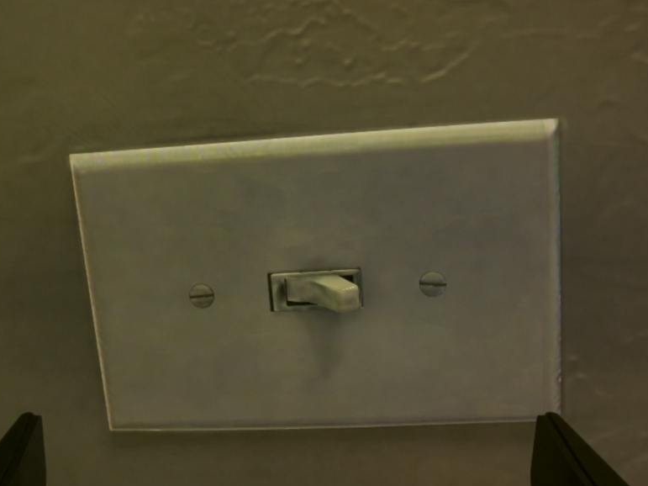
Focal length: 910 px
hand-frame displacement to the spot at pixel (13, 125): 6.8 cm to the left, 2.4 cm up, 12.0 cm forward.
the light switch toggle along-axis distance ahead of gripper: 9.6 cm.
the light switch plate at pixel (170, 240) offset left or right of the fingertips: 2.6 cm to the left.
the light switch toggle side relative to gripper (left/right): Right.
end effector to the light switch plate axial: 10.8 cm.
